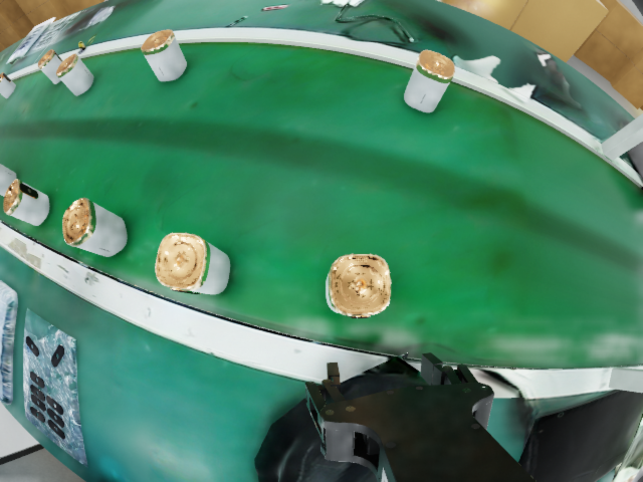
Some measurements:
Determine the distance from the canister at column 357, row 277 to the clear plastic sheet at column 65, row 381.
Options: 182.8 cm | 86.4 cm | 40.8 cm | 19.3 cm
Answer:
40.8 cm
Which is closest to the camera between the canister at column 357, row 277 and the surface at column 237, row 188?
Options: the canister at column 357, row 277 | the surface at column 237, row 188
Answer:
the canister at column 357, row 277
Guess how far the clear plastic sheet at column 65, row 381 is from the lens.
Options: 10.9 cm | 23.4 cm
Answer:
23.4 cm
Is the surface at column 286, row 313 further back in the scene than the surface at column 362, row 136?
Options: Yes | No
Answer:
No
